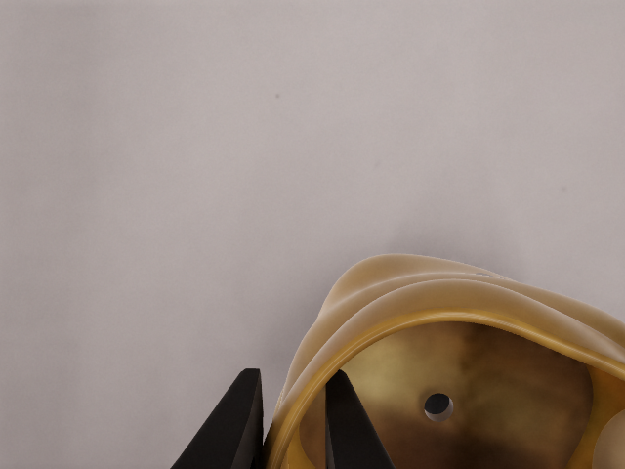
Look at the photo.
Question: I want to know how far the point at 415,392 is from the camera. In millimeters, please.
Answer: Around 168 mm.

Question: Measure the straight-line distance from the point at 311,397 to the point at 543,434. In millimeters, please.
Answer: Around 97 mm.

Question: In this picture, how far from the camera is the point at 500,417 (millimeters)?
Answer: Around 168 mm.

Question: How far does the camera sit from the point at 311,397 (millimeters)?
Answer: Around 96 mm.

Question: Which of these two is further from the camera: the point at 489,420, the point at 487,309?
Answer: The point at 489,420.

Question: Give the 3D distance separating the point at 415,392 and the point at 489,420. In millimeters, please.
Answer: Around 20 mm.

